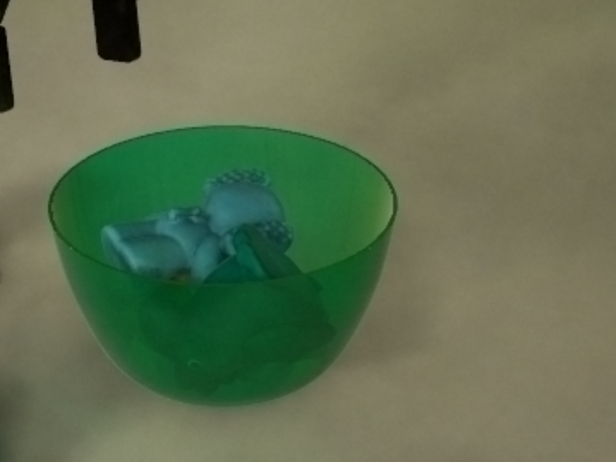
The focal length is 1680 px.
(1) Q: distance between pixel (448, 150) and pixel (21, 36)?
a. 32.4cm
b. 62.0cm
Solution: a. 32.4cm
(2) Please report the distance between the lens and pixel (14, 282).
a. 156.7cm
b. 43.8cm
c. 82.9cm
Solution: c. 82.9cm
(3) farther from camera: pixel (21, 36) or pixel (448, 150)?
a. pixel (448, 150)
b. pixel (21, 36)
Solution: b. pixel (21, 36)
